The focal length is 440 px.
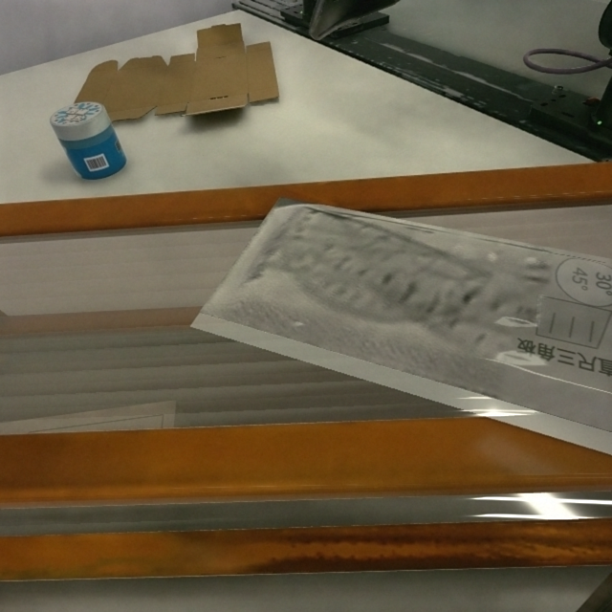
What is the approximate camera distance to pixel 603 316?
148mm

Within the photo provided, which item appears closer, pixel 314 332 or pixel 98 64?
pixel 314 332

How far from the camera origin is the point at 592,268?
0.161 m

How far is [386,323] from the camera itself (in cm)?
15.3

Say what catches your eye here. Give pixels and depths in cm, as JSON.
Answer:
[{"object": "brown cardboard box", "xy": [254, 77], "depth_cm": 71.0}, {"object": "blue round jar", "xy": [107, 160], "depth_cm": 53.4}, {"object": "clear plastic package", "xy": [400, 315], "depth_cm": 15.5}]

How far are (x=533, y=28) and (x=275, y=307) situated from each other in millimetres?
904

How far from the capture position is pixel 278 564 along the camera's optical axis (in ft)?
0.749

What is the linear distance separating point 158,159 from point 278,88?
9.58 inches

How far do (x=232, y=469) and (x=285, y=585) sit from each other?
159 mm

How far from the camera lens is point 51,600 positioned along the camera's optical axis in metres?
0.247

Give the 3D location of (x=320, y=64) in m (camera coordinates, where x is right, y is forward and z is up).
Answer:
(0.025, 0.739, 0.408)

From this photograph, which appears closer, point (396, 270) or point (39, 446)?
point (39, 446)

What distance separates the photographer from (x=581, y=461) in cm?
12.2

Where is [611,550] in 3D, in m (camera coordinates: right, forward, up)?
(0.155, 0.222, -0.124)

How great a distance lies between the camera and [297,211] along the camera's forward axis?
0.647 ft

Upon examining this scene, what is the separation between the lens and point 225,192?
21.5 cm

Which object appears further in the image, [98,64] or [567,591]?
[98,64]

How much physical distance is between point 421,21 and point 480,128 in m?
0.433
